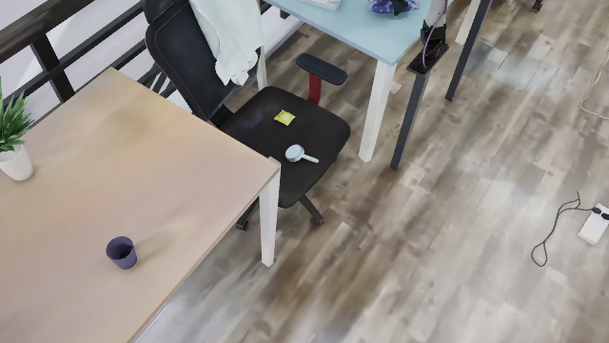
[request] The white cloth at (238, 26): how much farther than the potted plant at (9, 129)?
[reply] 1.7 ft.
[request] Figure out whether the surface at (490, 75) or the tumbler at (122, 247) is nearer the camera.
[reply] The tumbler at (122, 247).
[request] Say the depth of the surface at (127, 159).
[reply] 5.7 ft.
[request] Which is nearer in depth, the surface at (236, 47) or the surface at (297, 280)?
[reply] The surface at (236, 47).
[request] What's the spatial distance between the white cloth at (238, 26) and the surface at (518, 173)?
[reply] 5.3 ft.
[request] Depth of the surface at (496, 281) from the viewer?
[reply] 7.7 ft.
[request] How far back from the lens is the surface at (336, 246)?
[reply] 7.9 ft.
